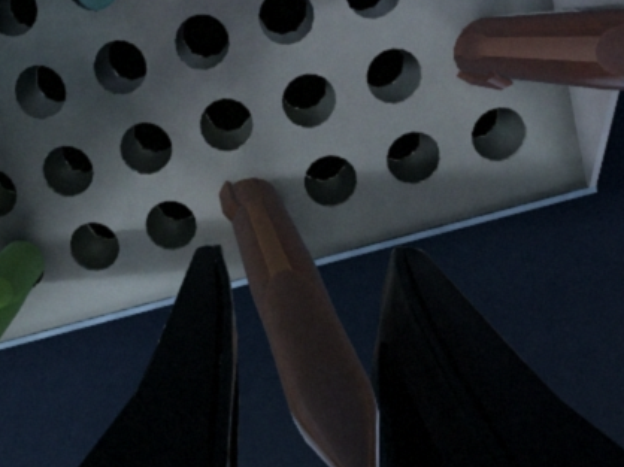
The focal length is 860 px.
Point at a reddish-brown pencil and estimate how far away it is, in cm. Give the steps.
Pixel: (538, 55)
Edges: (567, 10), (567, 85)
Apparent size = 85 - 10 = 75 px
True size ~ 1.2 cm
Distance from the camera = focal length * true size / apparent size = 860 * 1.2 / 75 = 13.8 cm
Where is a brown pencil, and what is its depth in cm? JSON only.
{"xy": [288, 273], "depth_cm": 12.4}
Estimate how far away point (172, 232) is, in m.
0.207
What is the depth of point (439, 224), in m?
0.182
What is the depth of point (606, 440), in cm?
7.4
